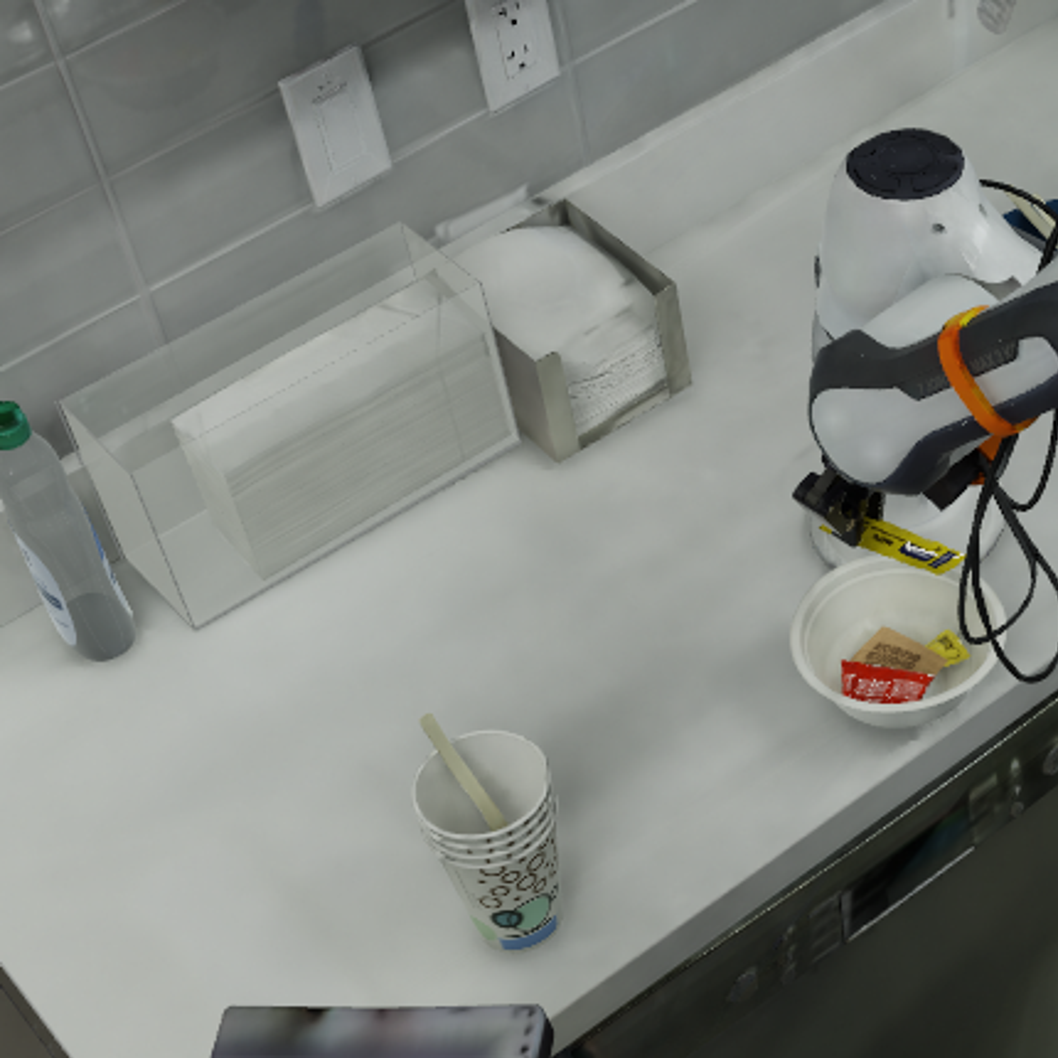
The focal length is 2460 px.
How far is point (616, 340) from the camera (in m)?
1.956
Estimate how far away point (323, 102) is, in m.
1.849
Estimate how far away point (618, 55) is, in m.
2.029
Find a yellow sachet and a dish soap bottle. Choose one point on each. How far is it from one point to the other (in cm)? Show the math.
Yellow sachet: at (874, 535), depth: about 170.9 cm
Dish soap bottle: at (50, 537), depth: about 176.8 cm
Gap across the image: about 59.1 cm
Depth gap = 176.8 - 170.9 = 5.9 cm
Distance = sqrt(gap across the image^2 + depth gap^2) = sqrt(59.1^2 + 5.9^2) = 59.4 cm
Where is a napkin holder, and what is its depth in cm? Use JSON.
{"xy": [547, 409], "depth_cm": 192.7}
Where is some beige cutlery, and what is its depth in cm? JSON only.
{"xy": [493, 810], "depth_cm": 159.4}
